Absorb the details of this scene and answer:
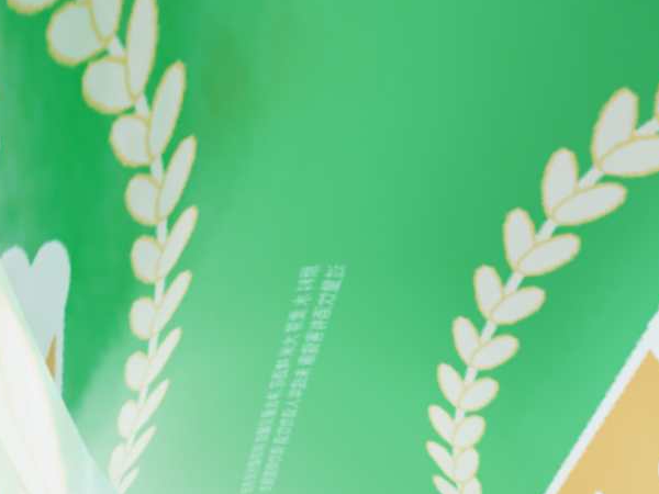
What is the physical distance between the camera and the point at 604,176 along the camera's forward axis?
0.079m

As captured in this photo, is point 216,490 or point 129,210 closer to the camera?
point 129,210

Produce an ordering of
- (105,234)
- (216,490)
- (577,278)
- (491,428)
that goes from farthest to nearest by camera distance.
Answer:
(216,490), (491,428), (577,278), (105,234)

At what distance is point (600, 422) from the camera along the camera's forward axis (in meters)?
0.093

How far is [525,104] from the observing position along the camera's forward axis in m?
0.077

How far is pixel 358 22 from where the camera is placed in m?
0.069

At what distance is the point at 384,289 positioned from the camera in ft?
0.323

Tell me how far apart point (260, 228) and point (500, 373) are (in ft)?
0.128

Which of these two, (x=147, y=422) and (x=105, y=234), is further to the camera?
(x=147, y=422)

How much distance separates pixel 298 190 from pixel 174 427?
0.138ft

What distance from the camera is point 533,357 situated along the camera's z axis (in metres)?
0.097

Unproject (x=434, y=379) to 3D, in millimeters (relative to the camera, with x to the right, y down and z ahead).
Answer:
(15, 19, 109)

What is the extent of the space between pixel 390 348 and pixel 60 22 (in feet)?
0.235

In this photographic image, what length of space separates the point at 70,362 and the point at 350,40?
39 millimetres

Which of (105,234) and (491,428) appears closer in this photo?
(105,234)

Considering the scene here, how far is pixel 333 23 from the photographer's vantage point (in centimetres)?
6.9

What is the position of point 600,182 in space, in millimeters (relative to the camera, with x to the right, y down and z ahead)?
(28, -7, 79)

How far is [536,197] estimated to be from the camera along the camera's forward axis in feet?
0.275

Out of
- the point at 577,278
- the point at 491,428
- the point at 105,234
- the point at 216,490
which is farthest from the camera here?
the point at 216,490

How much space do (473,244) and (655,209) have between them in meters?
0.021

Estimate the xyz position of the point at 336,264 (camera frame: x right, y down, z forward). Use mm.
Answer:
(1, 2, 94)

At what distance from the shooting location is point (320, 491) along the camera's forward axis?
0.136m
